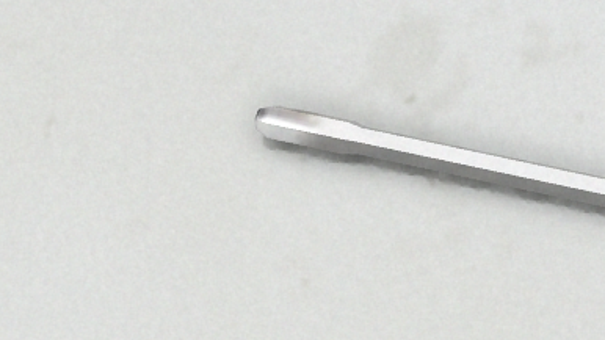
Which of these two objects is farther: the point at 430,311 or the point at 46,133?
the point at 46,133

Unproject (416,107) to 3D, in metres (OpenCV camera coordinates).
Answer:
(0.034, -0.019, 1.029)

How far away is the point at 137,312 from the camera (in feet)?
3.361

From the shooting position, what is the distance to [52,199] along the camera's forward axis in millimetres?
1051

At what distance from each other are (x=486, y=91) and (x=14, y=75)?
15.2 centimetres

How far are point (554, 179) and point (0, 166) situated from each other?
177 mm

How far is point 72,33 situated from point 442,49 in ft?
0.395

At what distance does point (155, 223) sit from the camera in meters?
1.037

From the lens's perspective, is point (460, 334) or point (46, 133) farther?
point (46, 133)

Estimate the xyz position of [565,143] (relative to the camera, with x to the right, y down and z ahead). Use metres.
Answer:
(0.076, -0.008, 1.009)

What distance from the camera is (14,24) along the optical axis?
1085 mm

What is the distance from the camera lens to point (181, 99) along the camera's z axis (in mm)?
1054

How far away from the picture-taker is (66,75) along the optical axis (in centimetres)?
107.1

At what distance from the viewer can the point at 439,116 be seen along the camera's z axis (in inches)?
40.37

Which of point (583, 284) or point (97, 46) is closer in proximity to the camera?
point (583, 284)

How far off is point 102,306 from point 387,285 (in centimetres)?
8.8

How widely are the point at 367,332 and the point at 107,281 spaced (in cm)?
8.5

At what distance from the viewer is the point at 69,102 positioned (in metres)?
1.066

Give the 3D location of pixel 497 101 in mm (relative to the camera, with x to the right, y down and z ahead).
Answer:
(57, -20, 1022)

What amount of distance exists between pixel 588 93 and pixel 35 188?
17.2 centimetres

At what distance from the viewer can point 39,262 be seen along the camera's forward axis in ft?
3.420
